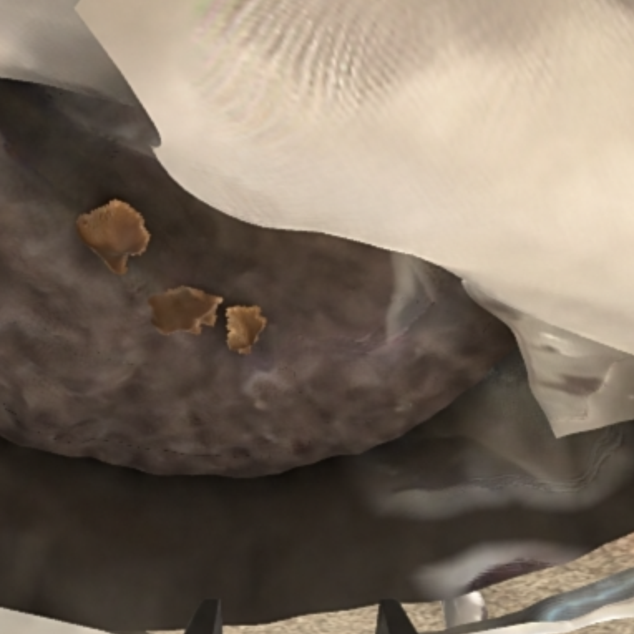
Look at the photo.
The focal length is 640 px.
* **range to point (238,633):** 40.6 cm
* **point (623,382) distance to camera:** 13.3 cm
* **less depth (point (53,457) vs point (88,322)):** Point (88,322)
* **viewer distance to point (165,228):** 15.5 cm
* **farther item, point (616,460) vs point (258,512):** Point (258,512)
